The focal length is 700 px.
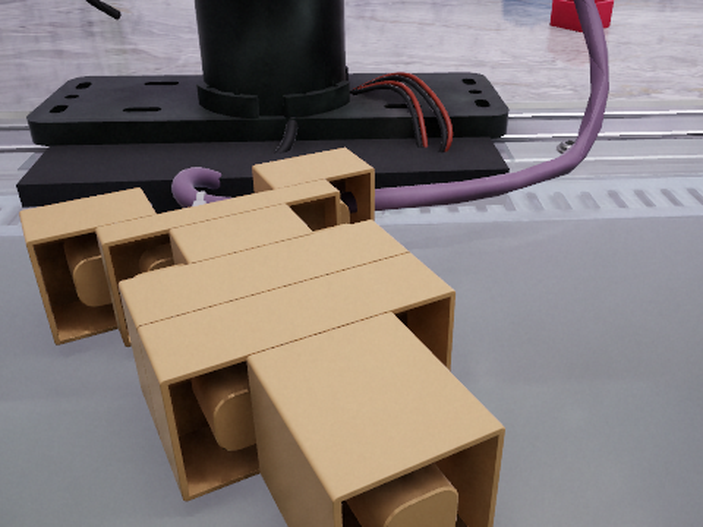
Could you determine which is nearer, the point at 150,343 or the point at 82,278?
the point at 150,343

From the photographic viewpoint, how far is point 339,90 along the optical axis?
29.6 centimetres

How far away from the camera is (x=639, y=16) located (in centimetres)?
54.9

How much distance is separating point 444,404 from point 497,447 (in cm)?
1.1

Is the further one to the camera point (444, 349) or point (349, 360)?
point (444, 349)

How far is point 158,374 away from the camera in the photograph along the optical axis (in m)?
0.13

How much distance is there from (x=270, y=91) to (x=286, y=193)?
0.348 ft

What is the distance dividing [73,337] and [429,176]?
0.452ft

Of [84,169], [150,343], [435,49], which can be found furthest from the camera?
[435,49]

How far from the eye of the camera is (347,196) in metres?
0.22

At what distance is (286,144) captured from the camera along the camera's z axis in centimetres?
28.2

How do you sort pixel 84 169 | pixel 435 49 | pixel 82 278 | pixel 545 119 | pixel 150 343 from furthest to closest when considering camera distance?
pixel 435 49 > pixel 545 119 > pixel 84 169 > pixel 82 278 > pixel 150 343

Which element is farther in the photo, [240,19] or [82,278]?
[240,19]

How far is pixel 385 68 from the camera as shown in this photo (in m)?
0.43

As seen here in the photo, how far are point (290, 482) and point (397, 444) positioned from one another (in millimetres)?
24

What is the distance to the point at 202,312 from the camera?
14.5 centimetres

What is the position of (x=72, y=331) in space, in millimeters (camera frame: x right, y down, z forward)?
(-75, 18, 192)

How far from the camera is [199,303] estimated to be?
0.486 ft

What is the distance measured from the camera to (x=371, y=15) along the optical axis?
0.56 metres

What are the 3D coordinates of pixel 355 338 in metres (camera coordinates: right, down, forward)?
(0.001, 0.015, 0.136)

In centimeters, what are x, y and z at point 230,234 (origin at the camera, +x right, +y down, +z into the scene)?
(-3.0, -0.7, 17.4)

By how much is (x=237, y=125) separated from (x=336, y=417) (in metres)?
0.20

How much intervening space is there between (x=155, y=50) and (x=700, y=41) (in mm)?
371
